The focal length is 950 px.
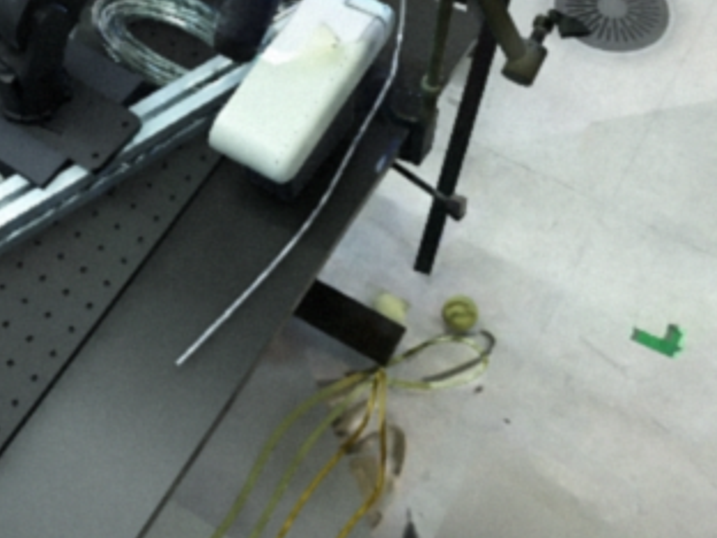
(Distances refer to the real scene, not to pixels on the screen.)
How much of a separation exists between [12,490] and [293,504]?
78.0 cm

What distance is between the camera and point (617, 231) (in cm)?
171.4

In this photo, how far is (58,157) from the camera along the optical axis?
809 millimetres

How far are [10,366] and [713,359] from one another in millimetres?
1211

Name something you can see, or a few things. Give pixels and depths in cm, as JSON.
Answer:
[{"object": "white rounded box", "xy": [322, 74], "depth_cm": 77.5}]

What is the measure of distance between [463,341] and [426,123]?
75.7cm

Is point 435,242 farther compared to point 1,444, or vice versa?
point 435,242

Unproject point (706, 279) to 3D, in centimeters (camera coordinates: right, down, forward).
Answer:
(59.6, 1.5, 167.8)

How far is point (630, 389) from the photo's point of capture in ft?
5.195

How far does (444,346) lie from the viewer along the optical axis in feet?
5.260

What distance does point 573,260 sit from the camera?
1684 mm

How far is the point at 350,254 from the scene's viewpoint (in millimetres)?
1673

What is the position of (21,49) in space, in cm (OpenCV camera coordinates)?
(-27.2, -17.7, 73.8)

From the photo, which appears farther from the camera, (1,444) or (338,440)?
(338,440)

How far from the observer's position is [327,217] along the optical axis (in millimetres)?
862

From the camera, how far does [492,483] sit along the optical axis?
1.506 m

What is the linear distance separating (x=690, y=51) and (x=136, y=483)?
5.064ft
